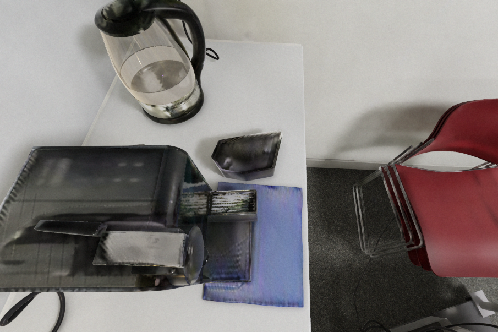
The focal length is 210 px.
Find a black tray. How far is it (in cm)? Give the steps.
Pixel: (241, 166)
Opposite edges: (215, 163), (279, 152)
Span in pixels = sqrt((279 - 215)^2 + (163 - 152)^2) = 65 px
Real span ≈ 15.0 cm
Distance = focal length * real span / span in pixels = 210 * 15.0 / 65 = 48.5 cm
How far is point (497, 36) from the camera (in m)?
0.692
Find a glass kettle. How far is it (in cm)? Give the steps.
Pixel: (170, 70)
Opposite edges: (117, 74), (204, 37)
Span in pixels = sqrt((204 - 117)^2 + (74 - 37)^2) = 95 px
Real span ≈ 20.9 cm
Distance = focal length * real span / span in pixels = 210 * 20.9 / 95 = 46.2 cm
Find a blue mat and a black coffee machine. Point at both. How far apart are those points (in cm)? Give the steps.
Blue mat: at (285, 257), depth ≈ 44.8 cm
Black coffee machine: at (151, 246), depth ≈ 20.9 cm
Gap across the image ≈ 17.6 cm
Depth gap = 44.8 - 20.9 = 23.9 cm
Straight-line distance = sqrt(gap across the image^2 + depth gap^2) = sqrt(17.6^2 + 23.9^2) = 29.7 cm
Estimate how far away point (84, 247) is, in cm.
22.3
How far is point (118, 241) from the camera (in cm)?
21.0
